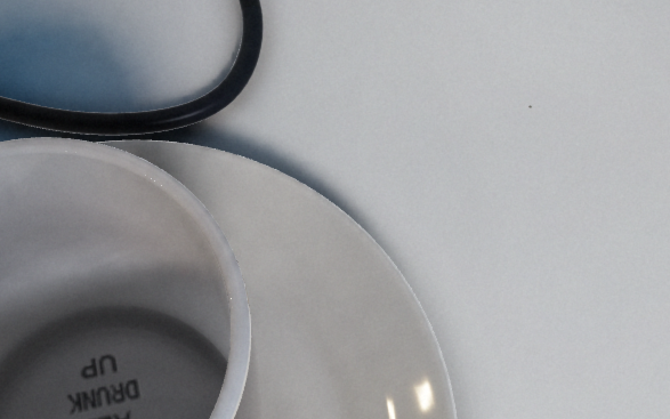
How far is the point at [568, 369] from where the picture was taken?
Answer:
About 30.0cm.
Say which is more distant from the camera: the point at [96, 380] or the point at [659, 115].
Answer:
The point at [659, 115].
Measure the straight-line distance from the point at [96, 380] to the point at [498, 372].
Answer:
About 11.8cm.
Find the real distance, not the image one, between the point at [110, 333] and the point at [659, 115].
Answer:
About 19.6cm.
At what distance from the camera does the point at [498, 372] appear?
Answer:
About 29.9cm.
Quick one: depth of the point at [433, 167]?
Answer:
About 33.1cm.
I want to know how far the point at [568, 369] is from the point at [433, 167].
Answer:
About 7.9cm.
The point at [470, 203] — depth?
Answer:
About 32.5cm.
